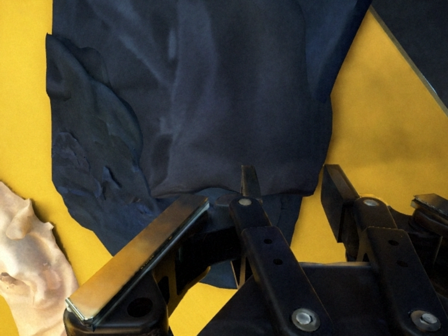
### From the wrist camera view, how far is pixel [222, 116] from the fingertips in centimetres? Answer in JSON.
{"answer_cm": 5.3}

### Looking down the gripper's axis, how far ahead of the tips is pixel [17, 252] in centimetres? Answer in JSON.
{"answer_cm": 10.4}

### What is the distance that the fingertips are from pixel [209, 32] in centimetres? Answer in JSON.
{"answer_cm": 8.7}

